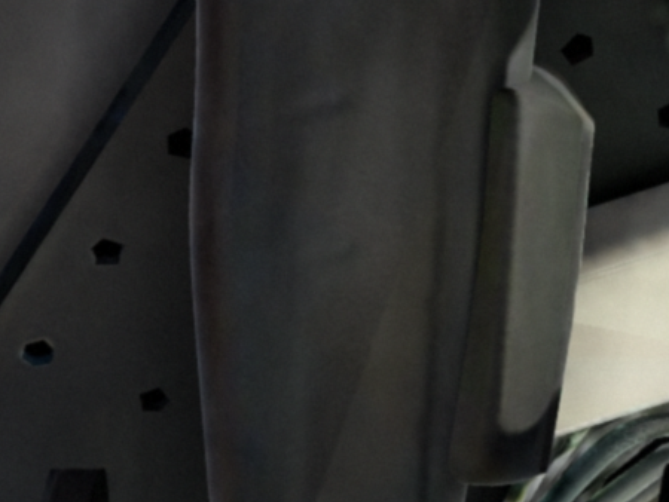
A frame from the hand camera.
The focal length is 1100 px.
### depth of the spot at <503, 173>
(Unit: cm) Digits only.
15.0

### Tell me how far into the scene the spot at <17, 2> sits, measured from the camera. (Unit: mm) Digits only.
182

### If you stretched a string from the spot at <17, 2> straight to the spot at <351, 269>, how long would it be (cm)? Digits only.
7.7

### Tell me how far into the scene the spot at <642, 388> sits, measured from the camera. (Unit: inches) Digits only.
8.3

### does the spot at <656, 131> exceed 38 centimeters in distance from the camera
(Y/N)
N

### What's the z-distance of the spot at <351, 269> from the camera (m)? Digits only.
0.152

